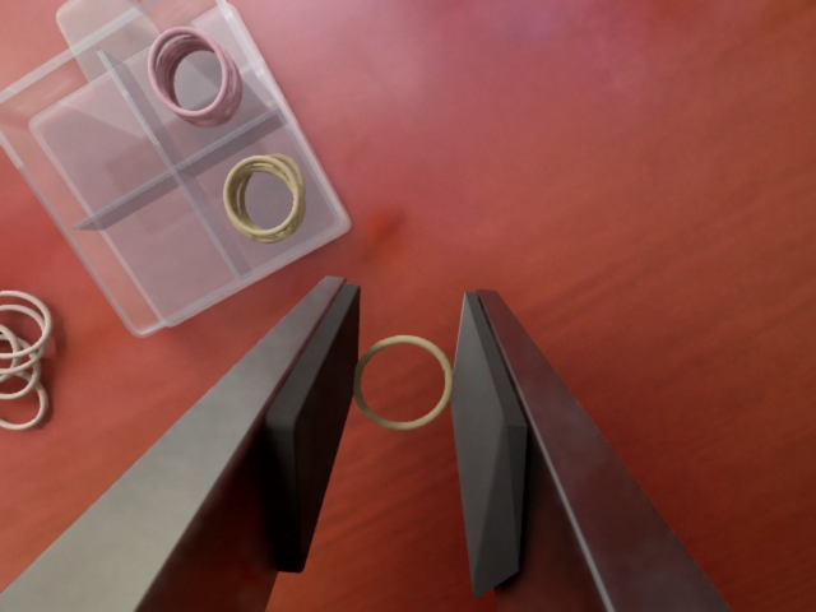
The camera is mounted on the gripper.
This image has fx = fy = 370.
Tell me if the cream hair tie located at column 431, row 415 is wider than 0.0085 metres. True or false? True.
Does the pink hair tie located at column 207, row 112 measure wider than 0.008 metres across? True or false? True.
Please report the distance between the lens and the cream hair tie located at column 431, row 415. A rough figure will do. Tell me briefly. That's 0.08 metres.
